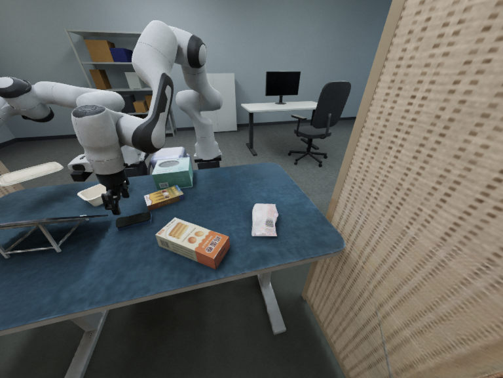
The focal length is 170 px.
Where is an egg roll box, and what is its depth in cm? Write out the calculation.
Position in the image: (209, 245)
Edges: (162, 228), (225, 254)
Apparent size = sqrt((225 - 162)^2 + (254 - 228)^2) = 68 px
Real size: about 22.7 cm
Distance = focal length * real size / apparent size = 170 * 22.7 / 68 = 56.8 cm
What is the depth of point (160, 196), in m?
0.769
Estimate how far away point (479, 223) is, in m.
0.314
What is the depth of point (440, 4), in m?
0.322
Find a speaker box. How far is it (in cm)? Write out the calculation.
Position in the image: (179, 168)
Edges: (152, 176), (192, 171)
Apparent size = sqrt((192 - 152)^2 + (176 - 171)^2) = 40 px
Real size: about 20.2 cm
Distance = focal length * real size / apparent size = 170 * 20.2 / 40 = 85.8 cm
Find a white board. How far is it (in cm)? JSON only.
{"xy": [94, 216], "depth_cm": 59.8}
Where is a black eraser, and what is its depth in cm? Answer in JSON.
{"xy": [134, 222], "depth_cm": 64.7}
